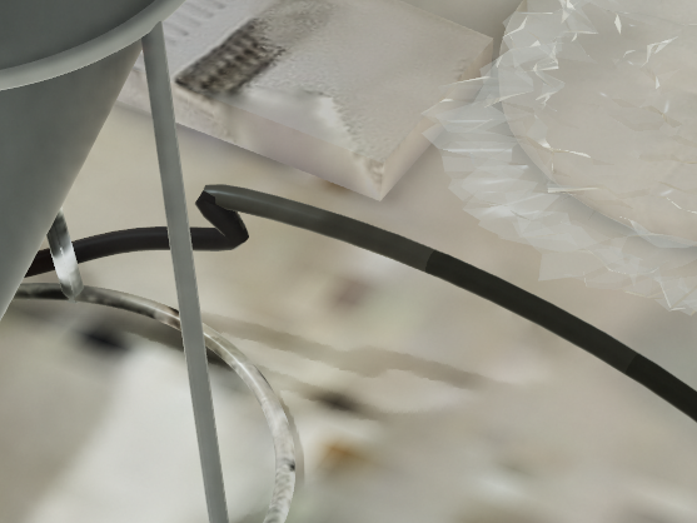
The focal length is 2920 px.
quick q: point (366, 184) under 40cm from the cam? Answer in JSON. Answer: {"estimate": false}
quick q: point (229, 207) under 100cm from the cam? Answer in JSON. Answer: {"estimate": true}
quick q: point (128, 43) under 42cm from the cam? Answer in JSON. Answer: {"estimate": false}
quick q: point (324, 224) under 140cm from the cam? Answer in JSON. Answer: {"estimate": true}
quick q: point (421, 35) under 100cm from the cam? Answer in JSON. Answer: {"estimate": true}
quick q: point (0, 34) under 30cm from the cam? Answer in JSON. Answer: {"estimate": false}
